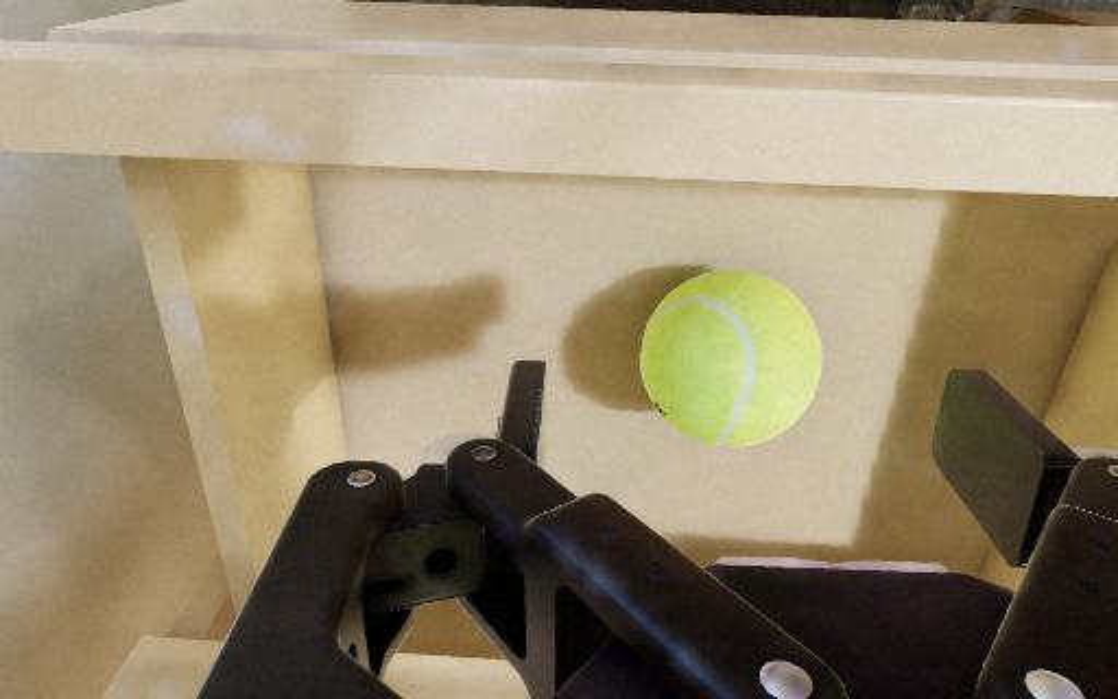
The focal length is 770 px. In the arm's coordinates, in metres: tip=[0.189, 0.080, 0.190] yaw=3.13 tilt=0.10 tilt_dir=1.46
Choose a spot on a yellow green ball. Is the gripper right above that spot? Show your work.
Yellow green ball: at (704, 354)
Spot straight below the gripper: (682, 189)
Gap right in the image ~ 0.005 m
Gap up in the image ~ -0.039 m
Image right, in the arm's axes = (cos(yaw), sin(yaw)) = (cos(3.13), sin(3.13)) = (-1.000, 0.012)
Image up, in the arm's axes = (-sin(yaw), cos(yaw)) = (-0.012, -1.000)
Move = gap right * image right + gap up * image up = 0.005 * (-1.000, 0.012) + (-0.039) * (-0.012, -1.000) = (-0.005, 0.039) m
Goal = tip + move = (0.189, 0.080) + (-0.005, 0.039) = (0.184, 0.119) m
Distance to move = sqrt((-0.005)**2 + 0.039**2) = 0.039 m
Lined up (within 0.02 m)? 0.039 >= 0.02, so no
